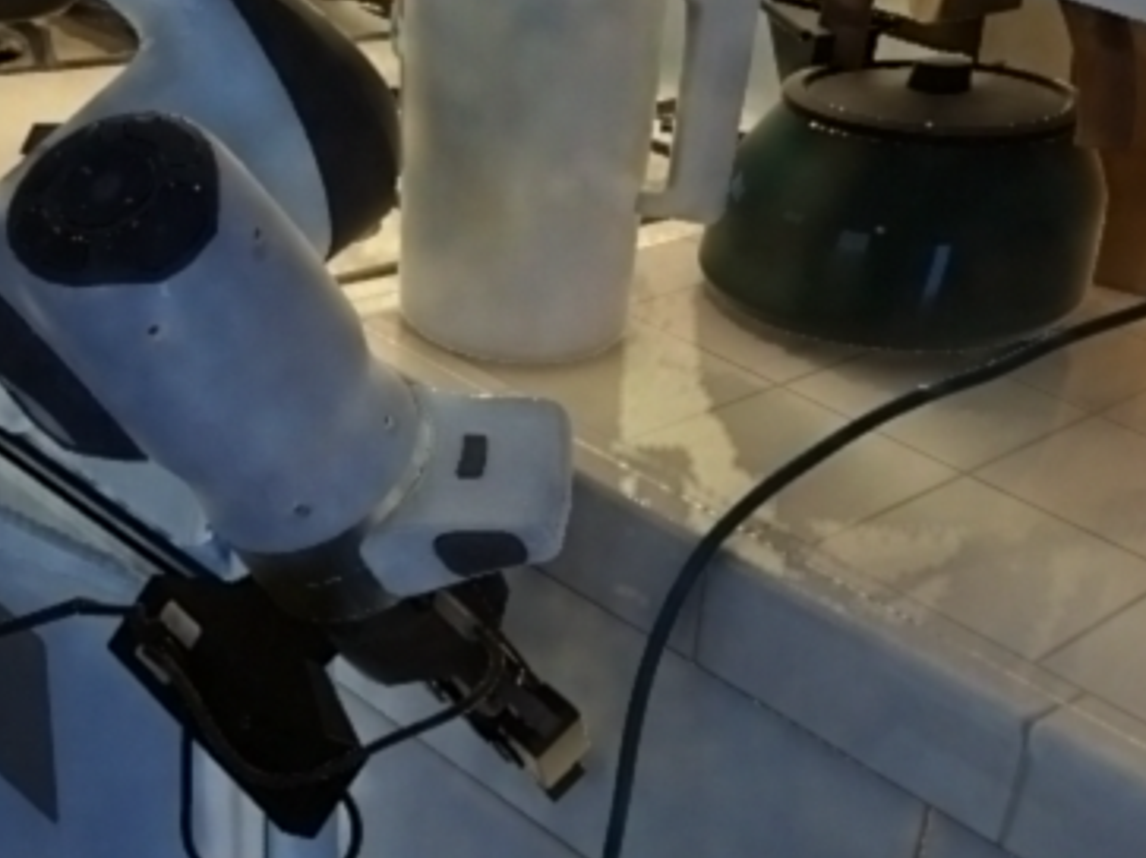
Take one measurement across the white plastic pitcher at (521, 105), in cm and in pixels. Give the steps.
Physical size ≈ 15.8 cm
Edge pixels: (400, 105), (745, 105)
Size in the image = 745 − 400 = 345 px
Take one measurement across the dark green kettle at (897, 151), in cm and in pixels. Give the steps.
Physical size ≈ 18.3 cm
Edge pixels: (761, 117), (1104, 203)
Size in the image = √((1104 − 761)² + (203 − 117)²) = 354 px
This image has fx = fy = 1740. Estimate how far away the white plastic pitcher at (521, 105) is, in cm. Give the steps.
Distance from the camera = focal length × physical size / size in the image = 1740 × 15.8 / 345 = 79.7 cm
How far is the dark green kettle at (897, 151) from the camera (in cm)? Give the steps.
Distance from the camera = focal length × physical size / size in the image = 1740 × 18.3 / 354 = 89.9 cm
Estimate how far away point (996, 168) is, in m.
0.86
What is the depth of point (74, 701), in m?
1.04
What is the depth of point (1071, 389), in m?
0.89
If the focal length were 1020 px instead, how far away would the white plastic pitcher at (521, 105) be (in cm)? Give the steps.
Distance from the camera = focal length × physical size / size in the image = 1020 × 15.8 / 345 = 46.7 cm
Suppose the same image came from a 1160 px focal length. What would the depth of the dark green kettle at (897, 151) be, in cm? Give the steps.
Distance from the camera = focal length × physical size / size in the image = 1160 × 18.3 / 354 = 60.0 cm
